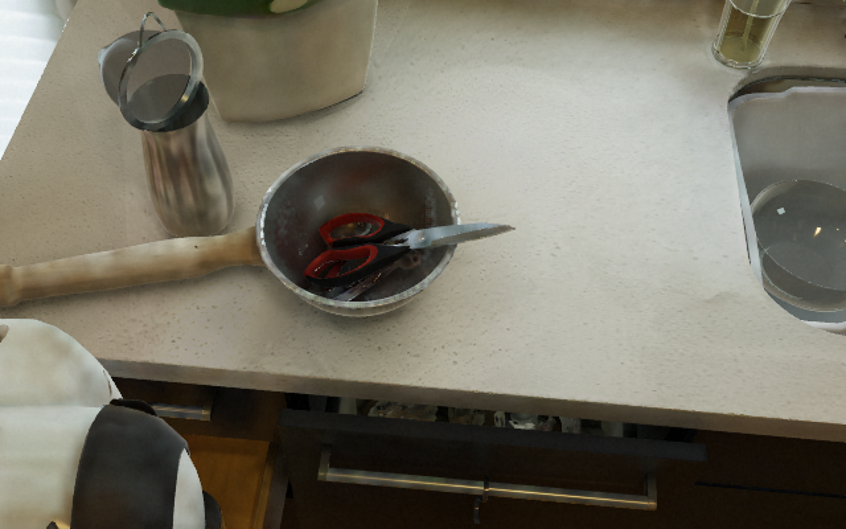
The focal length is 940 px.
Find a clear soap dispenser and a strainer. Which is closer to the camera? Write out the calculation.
Clear soap dispenser: pixel (742, 42), depth ≈ 113.4 cm
Strainer: pixel (160, 69), depth ≈ 90.3 cm
Compare the depths: 90.3 < 113.4
Closer to the camera: strainer
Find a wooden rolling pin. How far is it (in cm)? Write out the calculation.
Location: (151, 265)
Opposite edges: (127, 247), (132, 285)
Size in pixels = √((132 - 127)² + (285 - 247)²) = 38 px
True size ≈ 3.8 cm
Distance = focal length · true size / size in pixels = 940 · 3.8 / 38 = 94.0 cm
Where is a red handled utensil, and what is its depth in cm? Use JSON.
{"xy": [430, 240], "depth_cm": 90.7}
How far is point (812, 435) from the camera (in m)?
0.903
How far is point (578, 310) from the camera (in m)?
0.951
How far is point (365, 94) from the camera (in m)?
1.131
